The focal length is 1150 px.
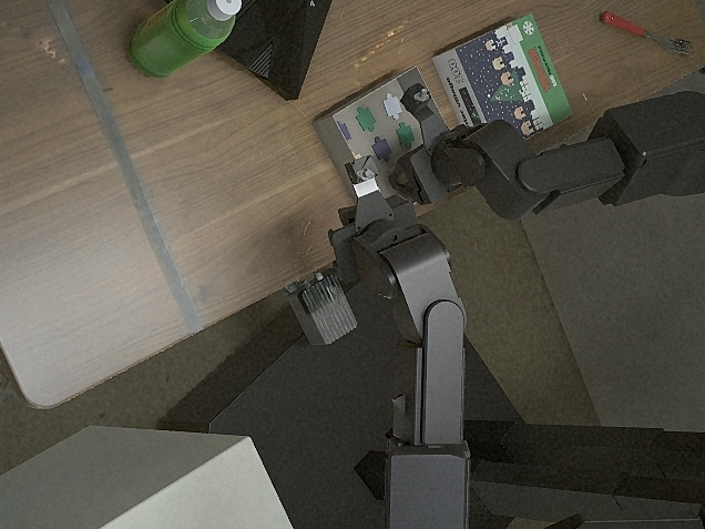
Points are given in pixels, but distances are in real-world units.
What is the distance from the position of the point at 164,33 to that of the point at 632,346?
1.69 meters

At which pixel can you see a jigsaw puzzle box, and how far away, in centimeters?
[508, 64], 159.2 centimeters

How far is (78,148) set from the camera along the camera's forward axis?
4.303 ft

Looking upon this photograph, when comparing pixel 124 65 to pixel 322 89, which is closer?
pixel 124 65

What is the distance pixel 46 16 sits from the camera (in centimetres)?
130.6

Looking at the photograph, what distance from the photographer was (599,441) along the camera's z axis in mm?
1746

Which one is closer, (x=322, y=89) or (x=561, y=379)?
(x=322, y=89)

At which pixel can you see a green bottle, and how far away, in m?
(157, 44), 1.283 m

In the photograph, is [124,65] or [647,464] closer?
[124,65]

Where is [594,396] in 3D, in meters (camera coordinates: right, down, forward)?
(0.593, 0.323, 2.817)

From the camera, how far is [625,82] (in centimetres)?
178.5

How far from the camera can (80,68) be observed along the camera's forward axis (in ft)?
4.34

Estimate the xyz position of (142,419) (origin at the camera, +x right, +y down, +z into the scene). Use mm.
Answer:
(-408, 301, 2235)

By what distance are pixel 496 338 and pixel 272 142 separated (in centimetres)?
138.0

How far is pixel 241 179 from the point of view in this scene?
1.42 metres

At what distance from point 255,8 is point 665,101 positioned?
20.47 inches

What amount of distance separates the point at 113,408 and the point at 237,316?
320 millimetres

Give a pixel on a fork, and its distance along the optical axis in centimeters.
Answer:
[616,20], 176.5 centimeters

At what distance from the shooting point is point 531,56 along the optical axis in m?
1.62

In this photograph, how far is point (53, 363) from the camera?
4.178 feet
